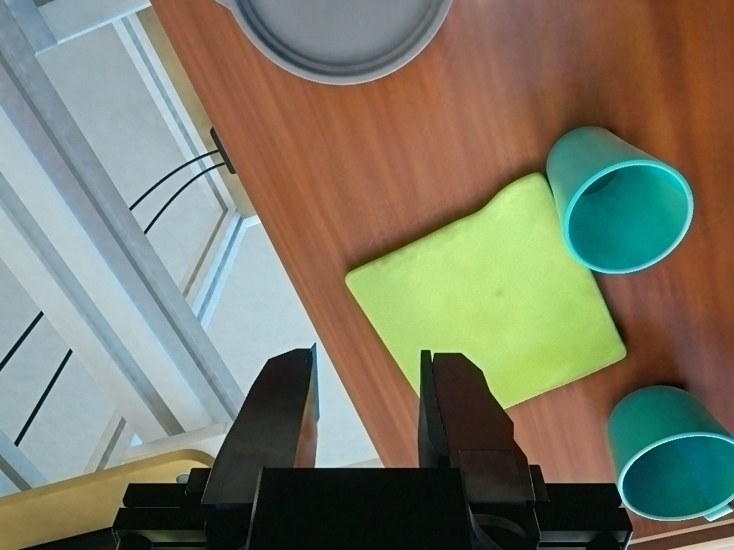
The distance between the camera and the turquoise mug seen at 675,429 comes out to 273 millimetres.
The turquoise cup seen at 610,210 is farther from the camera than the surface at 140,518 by 124 millimetres.
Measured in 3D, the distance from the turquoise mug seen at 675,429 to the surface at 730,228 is 90 millimetres.
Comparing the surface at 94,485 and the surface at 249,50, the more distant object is the surface at 94,485.
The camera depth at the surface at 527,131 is 246 millimetres.
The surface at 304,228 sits 270 millimetres from the camera.
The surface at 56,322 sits 252 millimetres from the camera.
